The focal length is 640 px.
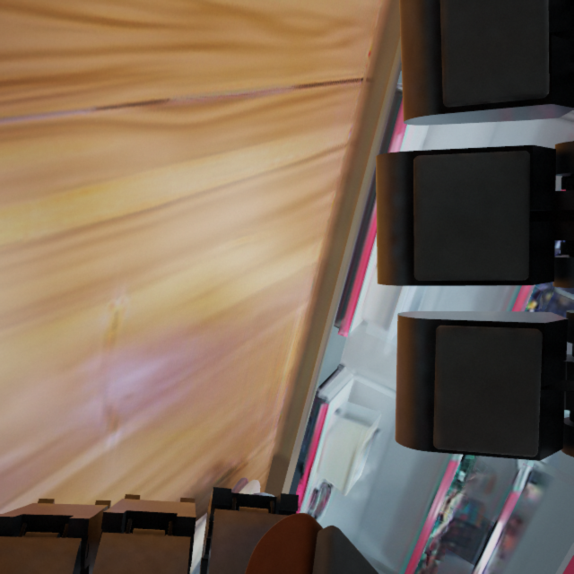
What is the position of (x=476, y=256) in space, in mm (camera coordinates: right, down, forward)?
(39, -6, 131)

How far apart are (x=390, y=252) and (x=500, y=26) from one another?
1.93 inches

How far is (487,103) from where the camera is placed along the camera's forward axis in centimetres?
12.7

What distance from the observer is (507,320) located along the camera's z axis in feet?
0.44

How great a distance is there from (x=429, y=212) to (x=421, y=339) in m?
0.03

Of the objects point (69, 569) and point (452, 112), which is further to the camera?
point (69, 569)

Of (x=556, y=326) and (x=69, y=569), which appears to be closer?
(x=556, y=326)

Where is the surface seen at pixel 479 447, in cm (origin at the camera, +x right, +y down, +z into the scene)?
(4.0, 3.3, 13.2)

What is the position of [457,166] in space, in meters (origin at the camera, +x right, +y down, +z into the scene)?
(0.035, -0.025, 0.130)

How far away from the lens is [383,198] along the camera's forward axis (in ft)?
0.46

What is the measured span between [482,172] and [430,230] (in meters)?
0.01

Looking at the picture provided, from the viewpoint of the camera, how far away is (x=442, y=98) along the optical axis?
0.13 m

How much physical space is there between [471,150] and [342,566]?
0.277 feet

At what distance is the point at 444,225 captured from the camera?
13.2 centimetres

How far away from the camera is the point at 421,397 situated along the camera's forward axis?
0.447ft

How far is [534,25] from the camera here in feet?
0.40

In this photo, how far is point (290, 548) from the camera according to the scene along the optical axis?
0.11m

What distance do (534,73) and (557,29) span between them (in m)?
0.01

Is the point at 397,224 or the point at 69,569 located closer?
the point at 397,224

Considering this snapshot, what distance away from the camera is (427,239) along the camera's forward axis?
13.3cm
